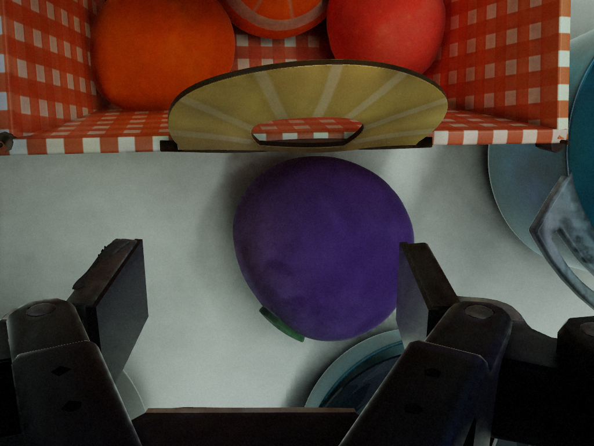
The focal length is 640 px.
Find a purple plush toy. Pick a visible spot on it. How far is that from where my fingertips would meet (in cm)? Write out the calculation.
Where the fingertips would meet: pixel (271, 268), depth ≈ 16.5 cm
Purple plush toy: pixel (352, 222), depth ≈ 23.9 cm
Forward = object depth - fingertip depth = 23.9 - 16.5 = 7.4 cm
Right of the fingertips ≈ 2.8 cm
Down from the fingertips ≈ -1.2 cm
Distance = √(forward² + right² + down²) = √(7.4² + 2.8² + (-1.2)²) = 8.0 cm
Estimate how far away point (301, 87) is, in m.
0.164
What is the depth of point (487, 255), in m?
0.314
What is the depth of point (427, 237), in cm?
30.8
